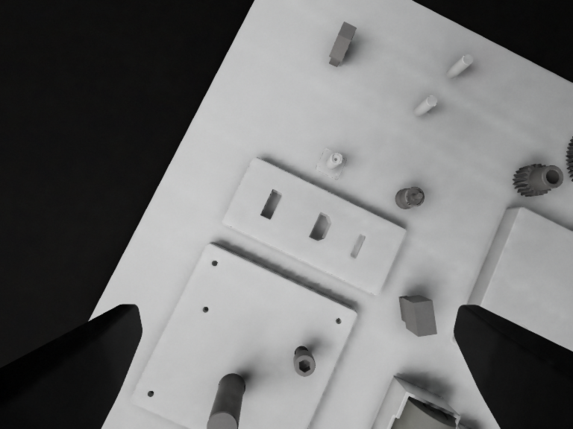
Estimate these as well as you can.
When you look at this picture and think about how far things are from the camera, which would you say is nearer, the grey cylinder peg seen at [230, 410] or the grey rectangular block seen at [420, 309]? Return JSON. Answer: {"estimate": "grey cylinder peg"}
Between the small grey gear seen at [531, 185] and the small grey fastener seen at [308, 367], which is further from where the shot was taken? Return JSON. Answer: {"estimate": "small grey gear"}
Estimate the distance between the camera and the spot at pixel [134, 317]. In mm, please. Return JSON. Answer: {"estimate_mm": 79}
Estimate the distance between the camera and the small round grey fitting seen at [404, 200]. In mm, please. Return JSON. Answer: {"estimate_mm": 202}
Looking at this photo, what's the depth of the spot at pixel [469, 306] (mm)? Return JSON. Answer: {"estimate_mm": 78}
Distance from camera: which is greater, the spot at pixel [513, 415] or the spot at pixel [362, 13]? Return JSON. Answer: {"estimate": "spot at pixel [362, 13]"}
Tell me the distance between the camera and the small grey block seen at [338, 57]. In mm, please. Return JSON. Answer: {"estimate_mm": 205}
